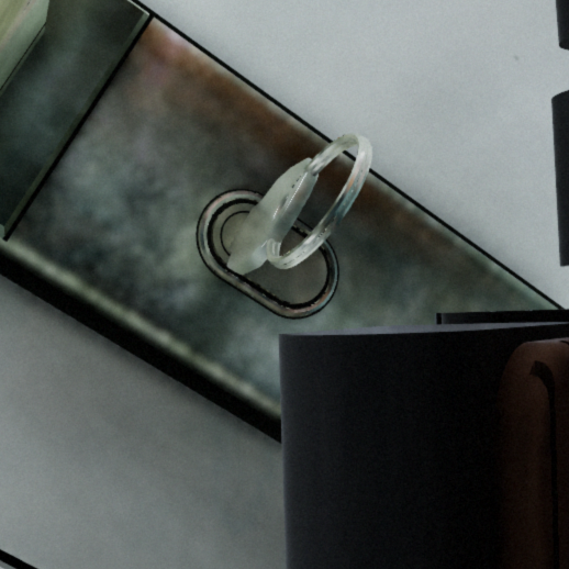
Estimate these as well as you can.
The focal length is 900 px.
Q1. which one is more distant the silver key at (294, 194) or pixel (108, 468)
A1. Pixel (108, 468) lies farther out.

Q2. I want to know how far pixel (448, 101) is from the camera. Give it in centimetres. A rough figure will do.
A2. Close to 25 cm.

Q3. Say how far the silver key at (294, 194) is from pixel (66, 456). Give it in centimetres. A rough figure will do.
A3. Approximately 8 cm.

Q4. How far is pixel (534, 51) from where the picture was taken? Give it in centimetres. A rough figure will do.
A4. It's roughly 26 cm from the lens.

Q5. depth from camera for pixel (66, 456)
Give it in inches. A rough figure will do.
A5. Looks like 8 in.

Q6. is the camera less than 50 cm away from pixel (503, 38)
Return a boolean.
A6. true

